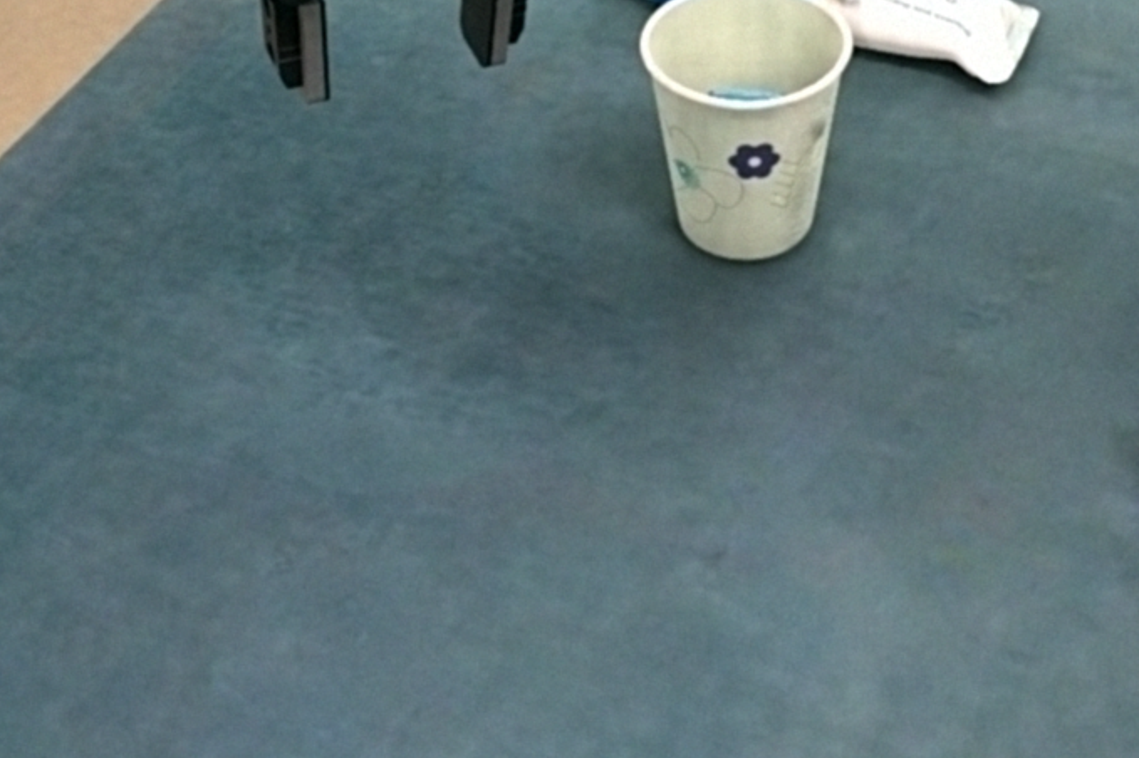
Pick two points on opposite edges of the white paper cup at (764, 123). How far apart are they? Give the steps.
Physical size ≈ 6.4 cm
Edges: (656, 98), (828, 138)
Apparent size = √((828 − 656)² + (138 − 98)²) = 177 px
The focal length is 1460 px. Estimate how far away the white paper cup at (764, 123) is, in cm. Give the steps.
Distance from the camera = focal length × physical size ÷ apparent size = 1460 × 6.4 ÷ 177 = 52.8 cm
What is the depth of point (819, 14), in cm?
52.9
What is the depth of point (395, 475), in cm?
51.5
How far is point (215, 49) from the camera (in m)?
0.680
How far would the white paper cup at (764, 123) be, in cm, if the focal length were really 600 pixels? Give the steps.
Distance from the camera = focal length × physical size ÷ apparent size = 600 × 6.4 ÷ 177 = 21.7 cm
